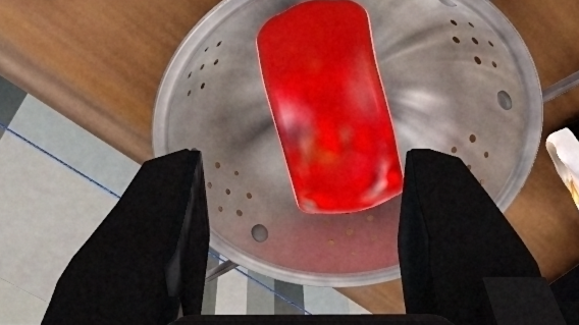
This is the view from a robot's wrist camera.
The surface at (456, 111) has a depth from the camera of 18 cm.
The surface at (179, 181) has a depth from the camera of 11 cm.
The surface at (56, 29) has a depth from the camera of 18 cm.
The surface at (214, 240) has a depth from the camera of 18 cm.
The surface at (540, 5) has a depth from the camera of 18 cm.
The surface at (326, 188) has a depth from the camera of 16 cm.
